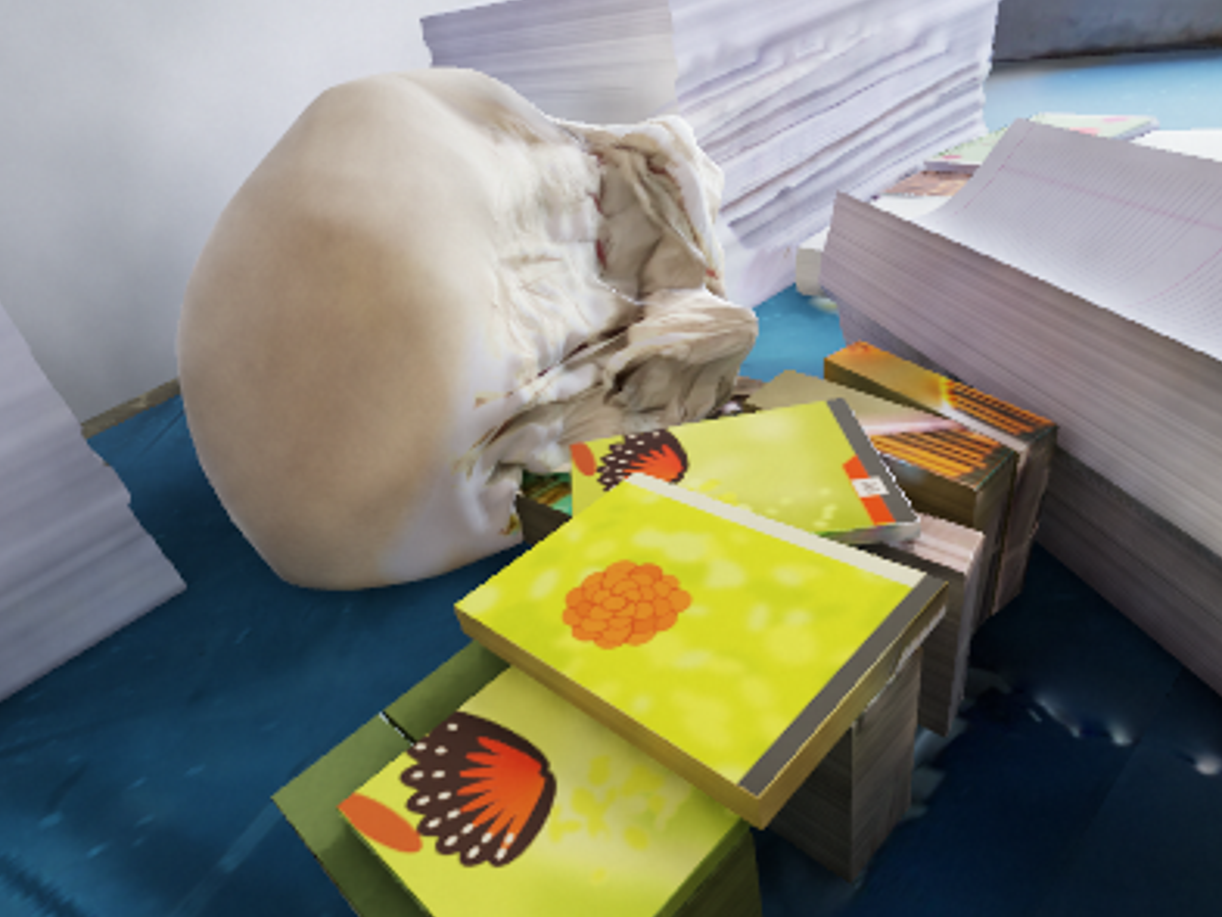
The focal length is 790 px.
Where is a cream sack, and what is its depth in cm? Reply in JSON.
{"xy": [384, 340], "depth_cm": 74.2}
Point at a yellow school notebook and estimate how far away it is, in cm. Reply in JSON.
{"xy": [660, 567], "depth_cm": 47.9}
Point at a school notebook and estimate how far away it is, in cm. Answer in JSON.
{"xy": [495, 834], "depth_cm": 38.8}
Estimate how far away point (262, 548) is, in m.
0.89
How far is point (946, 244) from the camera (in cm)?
69.9
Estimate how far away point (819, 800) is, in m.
0.48
